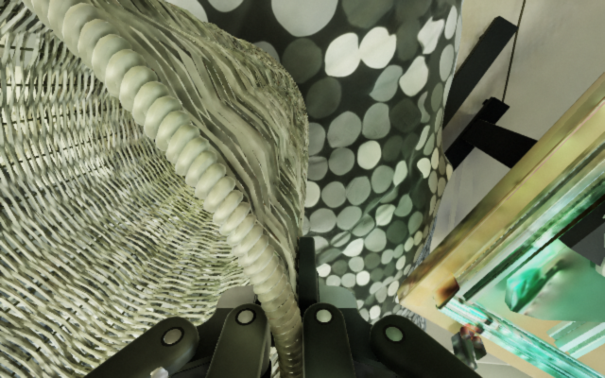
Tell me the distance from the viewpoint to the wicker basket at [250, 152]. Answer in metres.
about 0.077 metres
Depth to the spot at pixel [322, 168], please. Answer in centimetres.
about 40.1 centimetres
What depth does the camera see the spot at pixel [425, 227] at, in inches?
about 20.9 inches
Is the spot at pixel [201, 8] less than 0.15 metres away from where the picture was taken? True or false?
false
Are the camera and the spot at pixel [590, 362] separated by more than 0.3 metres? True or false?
true
